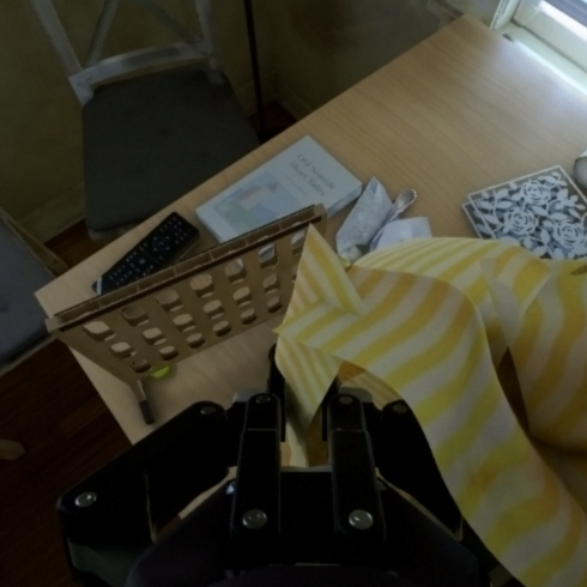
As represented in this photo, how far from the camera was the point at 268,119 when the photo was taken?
1764 mm

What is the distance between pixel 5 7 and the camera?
1.04m

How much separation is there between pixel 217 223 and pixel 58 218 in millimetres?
1082

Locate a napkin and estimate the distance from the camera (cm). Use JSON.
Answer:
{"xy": [371, 205], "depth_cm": 72.4}

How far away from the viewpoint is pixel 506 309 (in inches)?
5.84

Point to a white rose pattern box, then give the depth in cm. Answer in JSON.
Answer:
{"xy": [561, 207], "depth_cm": 68.1}

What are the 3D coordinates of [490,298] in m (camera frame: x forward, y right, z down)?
(0.154, 0.064, 0.002)

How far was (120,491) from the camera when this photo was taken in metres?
0.13

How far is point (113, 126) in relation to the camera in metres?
1.13

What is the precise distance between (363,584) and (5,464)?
4.961 feet

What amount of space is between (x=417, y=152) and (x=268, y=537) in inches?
29.30

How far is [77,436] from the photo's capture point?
1.32 metres

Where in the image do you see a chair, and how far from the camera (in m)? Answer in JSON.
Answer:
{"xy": [150, 56], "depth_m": 1.163}

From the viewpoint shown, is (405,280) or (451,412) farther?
(405,280)

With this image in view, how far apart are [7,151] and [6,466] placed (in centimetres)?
84.7

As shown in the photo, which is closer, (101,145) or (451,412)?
(451,412)

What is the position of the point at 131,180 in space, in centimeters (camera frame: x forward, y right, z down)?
(106.6, -36.0, -25.1)

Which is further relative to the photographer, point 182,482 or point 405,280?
point 182,482

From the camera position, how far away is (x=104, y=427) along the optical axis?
1332mm

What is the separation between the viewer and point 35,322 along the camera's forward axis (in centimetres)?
92.9
